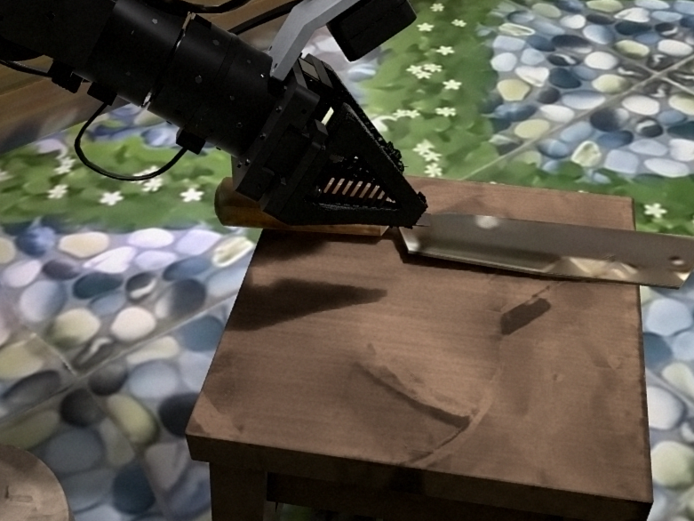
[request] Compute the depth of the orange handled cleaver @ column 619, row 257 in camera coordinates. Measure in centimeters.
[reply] I'd estimate 56.2 cm.
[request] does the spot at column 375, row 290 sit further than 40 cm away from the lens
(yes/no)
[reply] Yes
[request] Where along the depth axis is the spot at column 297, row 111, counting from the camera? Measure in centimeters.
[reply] It's 44.6 cm away.
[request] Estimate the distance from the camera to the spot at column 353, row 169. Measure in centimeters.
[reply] The spot at column 353, row 169 sits about 47.6 cm away.
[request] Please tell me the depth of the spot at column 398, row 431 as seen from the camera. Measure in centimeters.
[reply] I'd say 47.4 cm.
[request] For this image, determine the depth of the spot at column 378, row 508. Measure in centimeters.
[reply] 51.2 cm or so.
